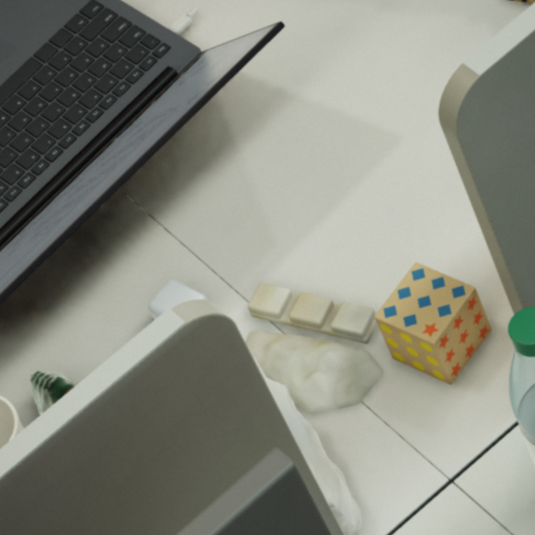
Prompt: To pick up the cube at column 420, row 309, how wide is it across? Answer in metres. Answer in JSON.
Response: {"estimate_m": 0.08}

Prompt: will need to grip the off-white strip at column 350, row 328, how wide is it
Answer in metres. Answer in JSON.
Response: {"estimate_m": 0.03}

